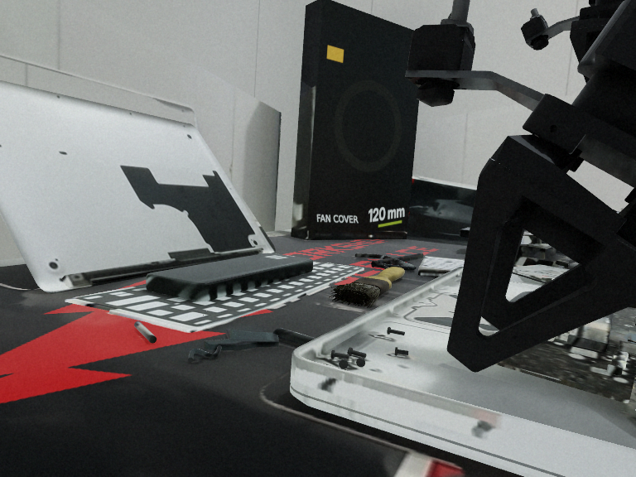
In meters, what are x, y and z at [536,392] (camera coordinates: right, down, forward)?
(0.087, 0.061, 0.188)

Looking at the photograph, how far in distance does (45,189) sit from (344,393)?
0.34m

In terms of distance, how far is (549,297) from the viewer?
24.2 cm

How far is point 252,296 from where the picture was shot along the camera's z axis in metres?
0.36

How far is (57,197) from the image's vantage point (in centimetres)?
40.3

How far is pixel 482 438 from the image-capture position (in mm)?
153

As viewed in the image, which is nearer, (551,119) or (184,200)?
(551,119)

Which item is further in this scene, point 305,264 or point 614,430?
point 305,264

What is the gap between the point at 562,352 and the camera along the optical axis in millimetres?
218

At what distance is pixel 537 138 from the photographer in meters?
0.18

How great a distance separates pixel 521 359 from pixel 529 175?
8.9 cm

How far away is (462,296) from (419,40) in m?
0.12

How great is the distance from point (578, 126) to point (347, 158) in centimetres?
66.1

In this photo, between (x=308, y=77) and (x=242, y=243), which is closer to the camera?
(x=242, y=243)

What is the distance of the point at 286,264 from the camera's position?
0.44 metres

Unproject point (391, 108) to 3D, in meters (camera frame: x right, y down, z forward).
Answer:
(0.132, -0.234, 0.853)

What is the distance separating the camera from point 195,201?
22.22 inches
